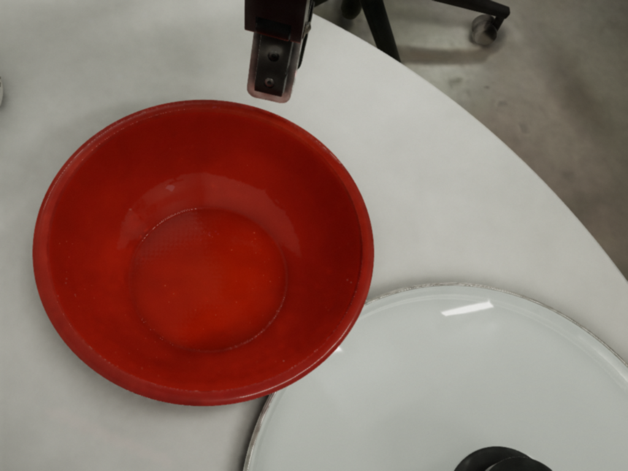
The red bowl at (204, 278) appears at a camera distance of 13.9 inches.
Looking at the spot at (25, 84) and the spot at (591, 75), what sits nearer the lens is the spot at (25, 84).
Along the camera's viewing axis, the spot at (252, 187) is 14.5 inches out.
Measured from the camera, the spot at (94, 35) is 16.3 inches away.
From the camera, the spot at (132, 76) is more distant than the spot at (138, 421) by 3.5 inches.
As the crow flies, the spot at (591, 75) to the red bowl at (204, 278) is 56.5 inches.
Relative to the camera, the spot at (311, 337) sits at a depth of 12.5 inches.
